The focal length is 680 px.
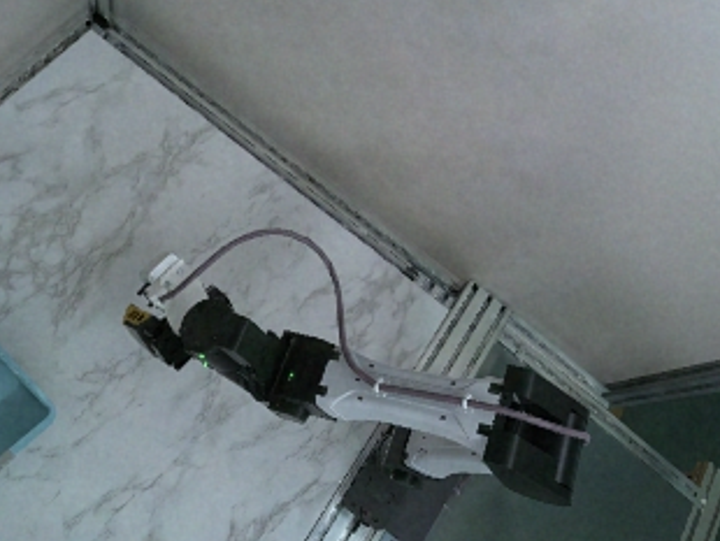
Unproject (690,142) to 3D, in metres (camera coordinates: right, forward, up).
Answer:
(0.336, 0.685, 0.130)

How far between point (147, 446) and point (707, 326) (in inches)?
29.74

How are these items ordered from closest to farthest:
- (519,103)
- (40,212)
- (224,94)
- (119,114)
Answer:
(519,103) < (40,212) < (119,114) < (224,94)

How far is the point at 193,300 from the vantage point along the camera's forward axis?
2.478 feet

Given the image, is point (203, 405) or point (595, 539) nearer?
point (203, 405)

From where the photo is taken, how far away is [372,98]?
917 millimetres

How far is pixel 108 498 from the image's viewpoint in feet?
2.856

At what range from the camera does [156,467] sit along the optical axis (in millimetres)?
898

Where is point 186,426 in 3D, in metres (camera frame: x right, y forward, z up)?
(-0.233, 0.924, -0.210)

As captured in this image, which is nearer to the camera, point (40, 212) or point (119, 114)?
point (40, 212)

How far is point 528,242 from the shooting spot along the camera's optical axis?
971 millimetres

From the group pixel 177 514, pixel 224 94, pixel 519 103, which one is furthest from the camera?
pixel 224 94

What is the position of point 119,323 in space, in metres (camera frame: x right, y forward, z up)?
(-0.328, 0.936, -0.073)

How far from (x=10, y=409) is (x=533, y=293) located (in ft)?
2.469

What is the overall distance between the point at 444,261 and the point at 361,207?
0.169 m

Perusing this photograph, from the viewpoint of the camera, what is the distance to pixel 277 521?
924 millimetres

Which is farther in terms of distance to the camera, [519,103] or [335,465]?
[335,465]

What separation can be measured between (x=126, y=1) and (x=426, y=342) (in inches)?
27.98

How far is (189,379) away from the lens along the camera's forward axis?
3.091 feet

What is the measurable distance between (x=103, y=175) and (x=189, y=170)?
4.75 inches

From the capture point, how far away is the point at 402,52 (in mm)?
817

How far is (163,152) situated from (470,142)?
1.513 feet

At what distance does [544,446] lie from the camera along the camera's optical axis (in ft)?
2.033
